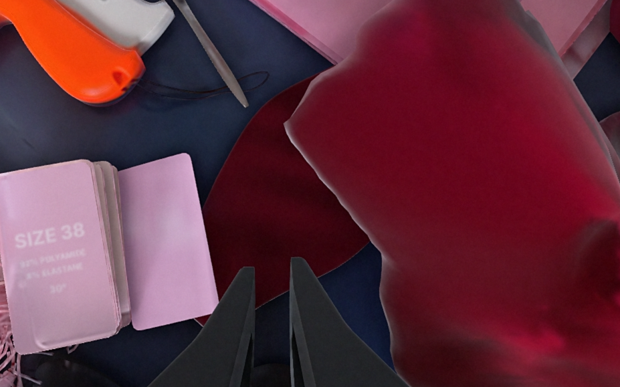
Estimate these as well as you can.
> please estimate depth for the surface at (437, 204)
[a] 15.2 centimetres
[b] 8.4 centimetres
[c] 4.7 centimetres
[d] 27.4 centimetres
a
> How far does the surface at (500, 155) lie from the point of view of this shot?
[a] 25.5 centimetres
[b] 13.5 centimetres
b
> Depth-wise, the surface at (233, 227) or the surface at (541, 347): which comes first?
[a] the surface at (233, 227)
[b] the surface at (541, 347)
b
> Which one is more in the foreground, the surface at (542, 254) or the surface at (606, 138)?
[a] the surface at (542, 254)
[b] the surface at (606, 138)
a
> Camera-to-surface at (212, 308) range?
[a] 23.8 centimetres
[b] 11.8 centimetres
a
